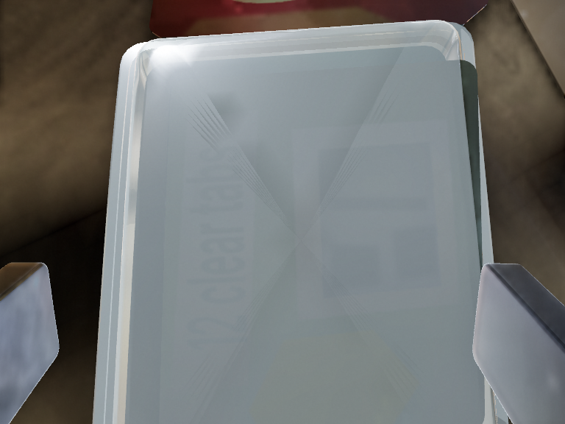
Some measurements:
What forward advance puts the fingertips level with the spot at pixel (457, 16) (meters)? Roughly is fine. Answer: 0.06 meters
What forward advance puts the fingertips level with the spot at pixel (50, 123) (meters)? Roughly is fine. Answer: 0.05 meters
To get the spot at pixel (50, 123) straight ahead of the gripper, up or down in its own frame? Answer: up
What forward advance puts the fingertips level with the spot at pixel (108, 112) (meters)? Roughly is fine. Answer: 0.05 meters
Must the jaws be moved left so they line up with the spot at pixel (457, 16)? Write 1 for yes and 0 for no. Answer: 0
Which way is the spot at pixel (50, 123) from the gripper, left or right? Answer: left
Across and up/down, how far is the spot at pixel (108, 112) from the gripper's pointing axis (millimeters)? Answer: 47 millimeters left, then 33 millimeters up
